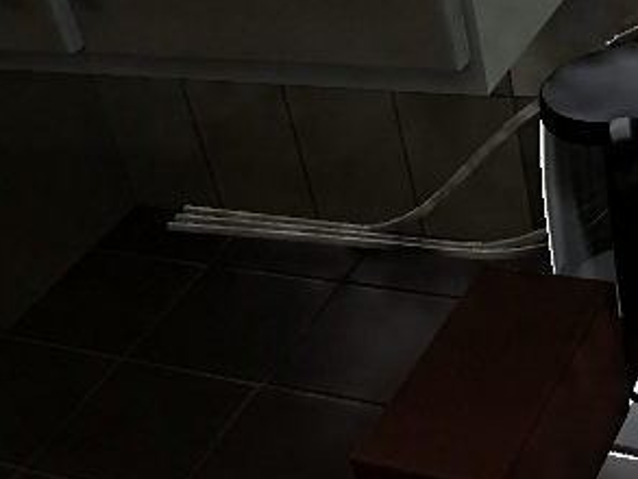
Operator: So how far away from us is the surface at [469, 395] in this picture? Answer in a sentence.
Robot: The surface at [469, 395] sits about 2.9 ft away.
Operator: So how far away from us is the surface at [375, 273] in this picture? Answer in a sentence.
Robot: The surface at [375, 273] sits about 4.2 ft away.
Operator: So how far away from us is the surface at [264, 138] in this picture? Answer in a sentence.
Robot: The surface at [264, 138] sits about 4.4 ft away.
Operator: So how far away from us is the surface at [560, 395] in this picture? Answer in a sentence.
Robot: The surface at [560, 395] sits about 2.9 ft away.
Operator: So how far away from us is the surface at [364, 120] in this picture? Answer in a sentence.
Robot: The surface at [364, 120] sits about 4.1 ft away.
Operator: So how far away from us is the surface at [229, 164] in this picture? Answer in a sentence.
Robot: The surface at [229, 164] sits about 4.5 ft away.
